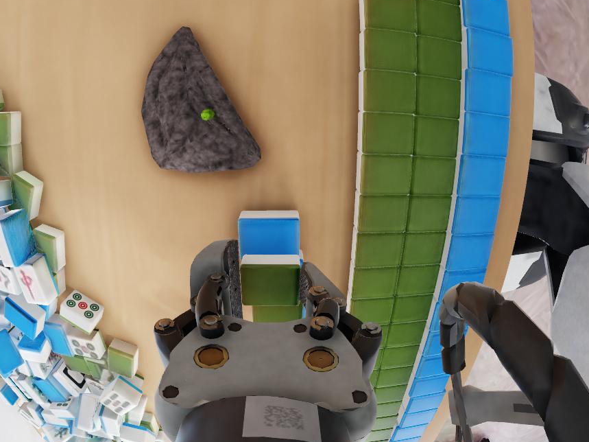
Query: Would you say the green tile seen at (444, 61) sits under 330 mm away from the camera? Answer yes or no.
Result: yes
Query: Which would the camera see as farther away: the spot at (574, 215) or the spot at (217, 407)?
Result: the spot at (574, 215)
Query: Distance from the spot at (485, 191) to the green tile seen at (444, 61) (mm)?
Result: ~101 mm
